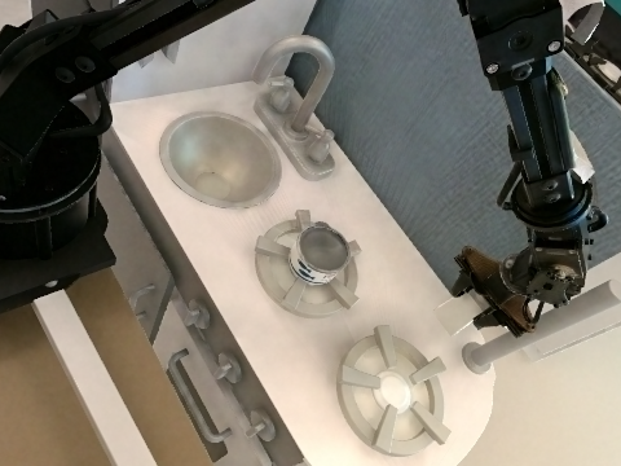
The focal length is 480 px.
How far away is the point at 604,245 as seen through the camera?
48.0cm

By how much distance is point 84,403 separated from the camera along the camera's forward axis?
0.292 m

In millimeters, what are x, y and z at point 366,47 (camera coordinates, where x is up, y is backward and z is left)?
(242, -624, -73)

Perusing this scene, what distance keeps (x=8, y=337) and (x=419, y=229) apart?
49.1 cm

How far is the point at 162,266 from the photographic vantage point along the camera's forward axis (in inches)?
22.74

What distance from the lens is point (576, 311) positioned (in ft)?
1.557

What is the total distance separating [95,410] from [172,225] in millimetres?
275

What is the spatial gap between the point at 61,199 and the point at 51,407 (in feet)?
0.481

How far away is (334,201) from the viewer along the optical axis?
0.658 meters

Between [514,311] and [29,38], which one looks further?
[514,311]

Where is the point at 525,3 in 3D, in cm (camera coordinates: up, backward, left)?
(7.9, -16.7, -7.4)

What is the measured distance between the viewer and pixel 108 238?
730 mm

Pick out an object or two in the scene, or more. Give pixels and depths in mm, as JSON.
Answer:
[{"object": "spout", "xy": [298, 42], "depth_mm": 538}, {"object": "white shaker", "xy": [449, 311], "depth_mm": 545}, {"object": "oven knob", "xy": [224, 369], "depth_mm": 514}, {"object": "sink bowl", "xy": [217, 175], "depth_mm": 678}, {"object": "tap handle", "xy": [320, 145], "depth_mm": 642}, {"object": "round container", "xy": [321, 246], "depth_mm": 540}]

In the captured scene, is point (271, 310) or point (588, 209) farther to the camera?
point (271, 310)

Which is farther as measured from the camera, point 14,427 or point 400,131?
point 400,131

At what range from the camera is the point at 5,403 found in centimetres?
31.5

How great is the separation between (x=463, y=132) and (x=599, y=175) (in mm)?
150

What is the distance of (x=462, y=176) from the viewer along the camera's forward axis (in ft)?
1.895
